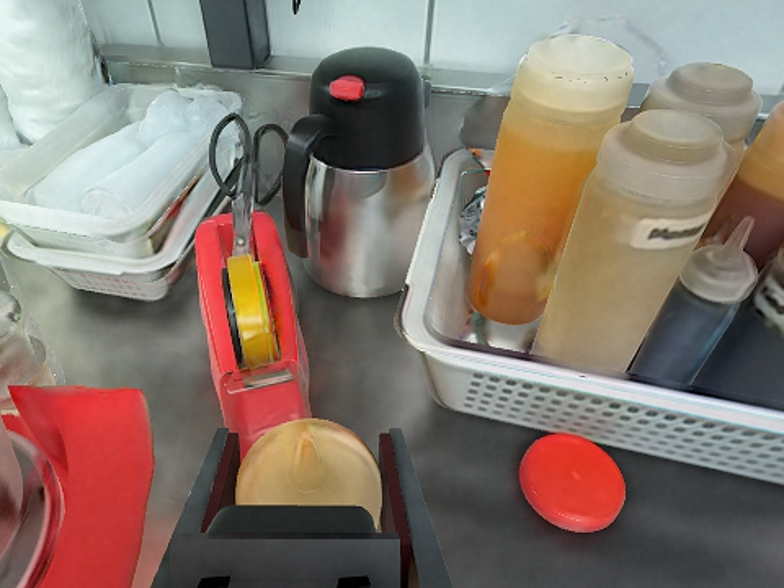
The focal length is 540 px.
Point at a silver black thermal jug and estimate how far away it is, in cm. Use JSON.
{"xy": [356, 134], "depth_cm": 40.8}
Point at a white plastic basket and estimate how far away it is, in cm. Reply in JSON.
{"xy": [667, 412], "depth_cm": 32.5}
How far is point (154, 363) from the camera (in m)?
0.460
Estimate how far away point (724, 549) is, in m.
0.331
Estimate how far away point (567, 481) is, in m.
0.352
